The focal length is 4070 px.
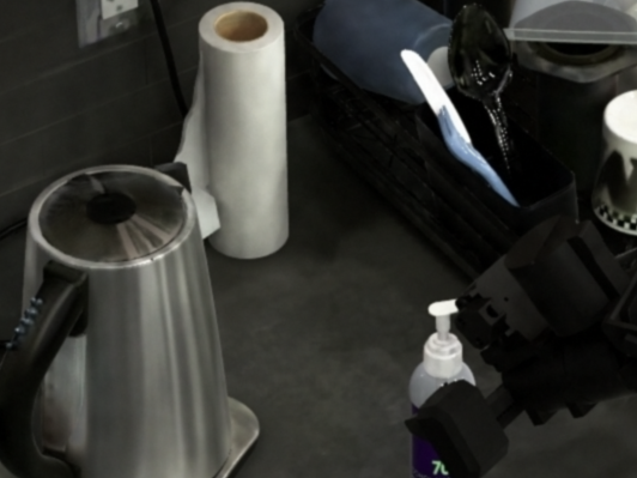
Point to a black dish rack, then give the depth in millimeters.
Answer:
(345, 80), 3207 millimeters

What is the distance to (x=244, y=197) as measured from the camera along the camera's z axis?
10.465 ft

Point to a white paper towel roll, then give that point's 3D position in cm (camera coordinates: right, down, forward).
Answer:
(238,162), at (-6.2, -6.0, 316.9)

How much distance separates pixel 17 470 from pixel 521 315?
38.6 centimetres

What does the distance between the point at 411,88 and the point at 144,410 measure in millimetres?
418

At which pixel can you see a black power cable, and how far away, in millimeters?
(180, 100), 3206 millimeters

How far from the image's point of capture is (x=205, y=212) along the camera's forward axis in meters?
3.194

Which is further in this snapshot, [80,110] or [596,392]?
[80,110]

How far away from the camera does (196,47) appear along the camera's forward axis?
10.707 feet

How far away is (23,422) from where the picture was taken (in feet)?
9.371

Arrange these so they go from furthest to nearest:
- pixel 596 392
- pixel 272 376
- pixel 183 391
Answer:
pixel 272 376
pixel 183 391
pixel 596 392

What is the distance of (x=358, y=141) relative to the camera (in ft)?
10.722

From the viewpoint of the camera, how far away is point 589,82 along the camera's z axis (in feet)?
10.245

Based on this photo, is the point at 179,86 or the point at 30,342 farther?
the point at 179,86

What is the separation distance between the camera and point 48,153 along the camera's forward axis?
10.611 ft

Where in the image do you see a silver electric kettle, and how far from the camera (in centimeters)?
(86, 437), 293.6 centimeters

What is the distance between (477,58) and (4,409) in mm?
503

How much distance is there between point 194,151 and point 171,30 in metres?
0.120

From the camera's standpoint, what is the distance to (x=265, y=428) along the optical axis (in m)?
3.073

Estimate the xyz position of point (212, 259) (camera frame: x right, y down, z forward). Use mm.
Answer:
(-84, 16, 3230)

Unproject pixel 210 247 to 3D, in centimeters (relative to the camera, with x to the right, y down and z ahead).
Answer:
(-8.6, 0.7, 324.2)
